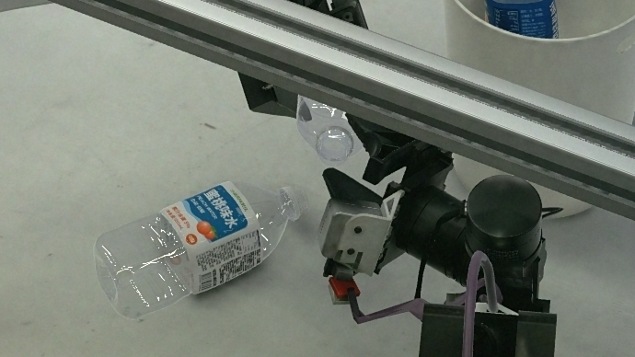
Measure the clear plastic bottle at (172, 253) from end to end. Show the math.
Real span ≈ 19.0 cm
Opposite edges: (100, 284), (297, 202)
Span in pixels = √((297 - 100)² + (284 - 202)²) = 213 px
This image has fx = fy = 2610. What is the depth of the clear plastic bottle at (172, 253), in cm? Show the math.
Depth = focal length × real span / span in pixels = 2610 × 19.0 / 213 = 232.8 cm
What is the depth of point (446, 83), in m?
1.225
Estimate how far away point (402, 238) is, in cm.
203.5
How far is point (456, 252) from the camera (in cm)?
202.1
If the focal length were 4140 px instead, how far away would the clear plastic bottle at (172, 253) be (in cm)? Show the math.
Depth = focal length × real span / span in pixels = 4140 × 19.0 / 213 = 369.3 cm
